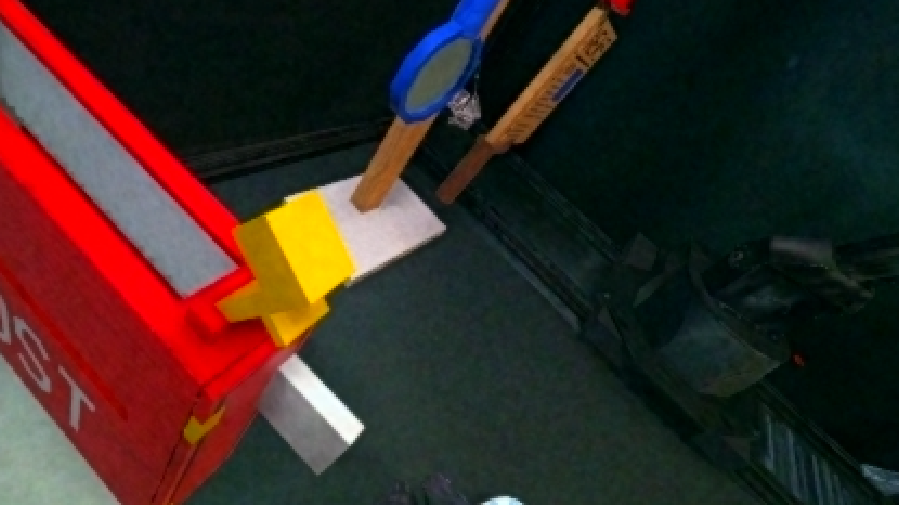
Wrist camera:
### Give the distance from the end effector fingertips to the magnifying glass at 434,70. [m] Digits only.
0.194

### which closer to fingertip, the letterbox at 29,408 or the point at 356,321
letterbox

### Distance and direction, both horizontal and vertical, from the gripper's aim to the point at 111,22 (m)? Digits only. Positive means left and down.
0.179, -0.124

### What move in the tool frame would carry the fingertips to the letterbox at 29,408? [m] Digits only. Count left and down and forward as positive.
0.191, 0.062, 0.099

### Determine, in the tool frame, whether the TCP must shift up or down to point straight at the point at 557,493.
down

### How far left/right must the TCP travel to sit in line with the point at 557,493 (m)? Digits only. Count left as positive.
-0.107

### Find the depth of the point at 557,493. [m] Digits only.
0.342

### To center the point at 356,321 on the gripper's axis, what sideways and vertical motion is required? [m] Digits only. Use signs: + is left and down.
0.052, 0.098

